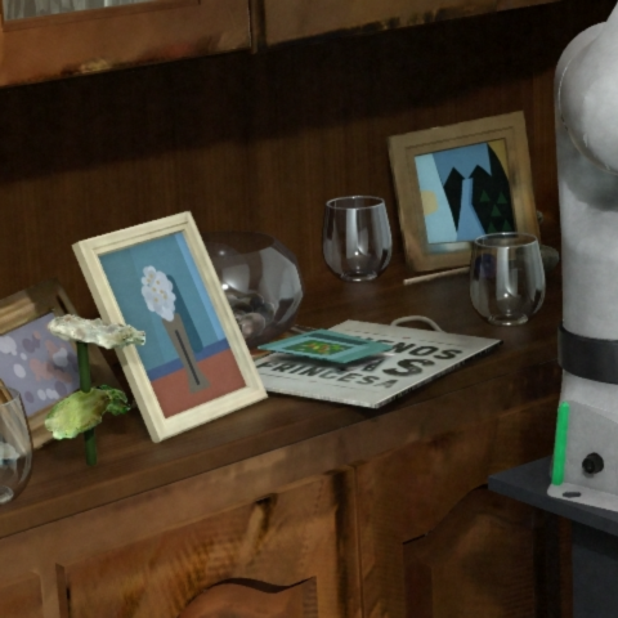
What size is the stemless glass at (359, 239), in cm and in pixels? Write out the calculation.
Real size: about 8.3 cm
Edge pixels: (321, 239), (392, 239)
Size in the image = 392 - 321 = 71 px
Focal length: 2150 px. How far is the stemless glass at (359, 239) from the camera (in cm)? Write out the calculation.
Depth = focal length * real size / size in the image = 2150 * 8.3 / 71 = 251.3 cm
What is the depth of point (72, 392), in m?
2.07
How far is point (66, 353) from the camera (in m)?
2.09
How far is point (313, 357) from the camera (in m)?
2.18
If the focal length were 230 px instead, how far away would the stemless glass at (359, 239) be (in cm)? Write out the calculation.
Depth = focal length * real size / size in the image = 230 * 8.3 / 71 = 26.9 cm
